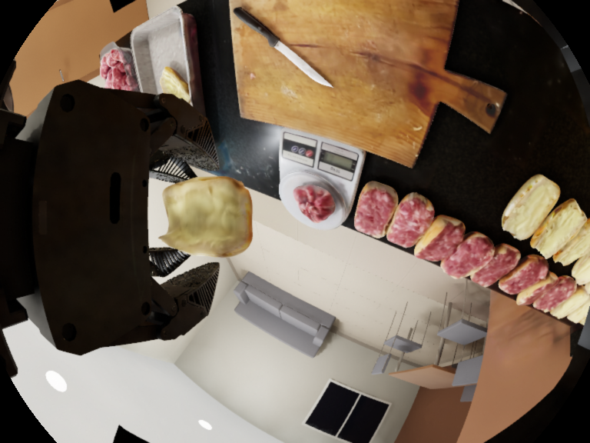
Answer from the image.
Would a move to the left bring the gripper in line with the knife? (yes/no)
No
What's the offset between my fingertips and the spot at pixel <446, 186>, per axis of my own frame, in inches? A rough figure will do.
right 12 / up 2 / forward 5
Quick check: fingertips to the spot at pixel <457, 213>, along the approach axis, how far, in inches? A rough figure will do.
6
